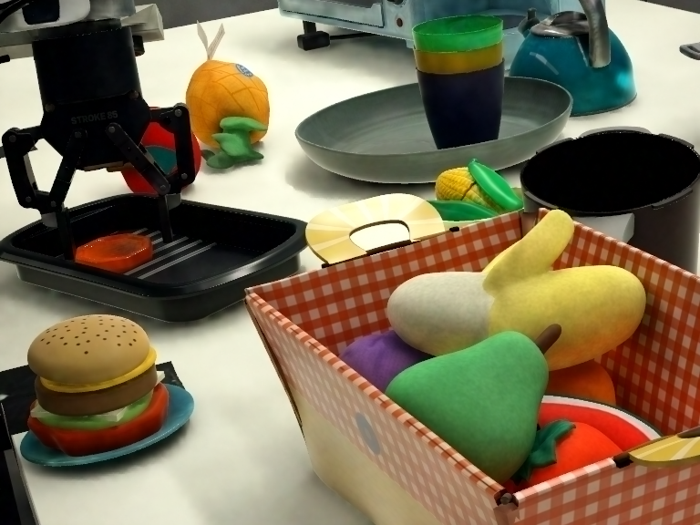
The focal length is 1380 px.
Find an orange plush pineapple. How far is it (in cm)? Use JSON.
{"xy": [220, 106], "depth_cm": 129.7}
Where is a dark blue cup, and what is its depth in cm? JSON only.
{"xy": [474, 118], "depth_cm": 116.0}
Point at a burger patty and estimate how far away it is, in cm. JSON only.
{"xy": [109, 398], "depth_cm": 75.4}
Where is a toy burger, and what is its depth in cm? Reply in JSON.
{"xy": [71, 358], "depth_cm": 74.9}
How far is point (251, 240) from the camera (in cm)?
105.1
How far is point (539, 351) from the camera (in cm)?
61.5
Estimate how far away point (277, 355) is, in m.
0.71
